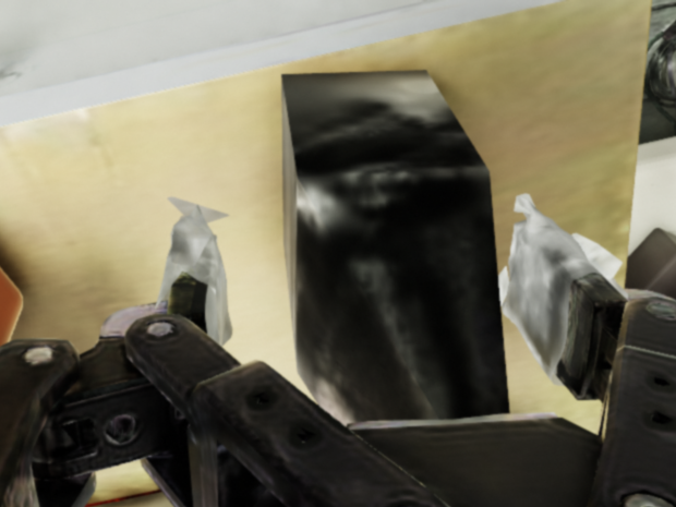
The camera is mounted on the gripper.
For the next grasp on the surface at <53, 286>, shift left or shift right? The surface at <53, 286>? left.
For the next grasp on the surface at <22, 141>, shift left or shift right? The surface at <22, 141>? left.
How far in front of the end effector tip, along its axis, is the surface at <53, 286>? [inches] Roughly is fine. The surface at <53, 286> is 3 in ahead.
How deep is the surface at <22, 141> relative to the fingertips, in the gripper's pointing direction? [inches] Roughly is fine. 2 in or so.
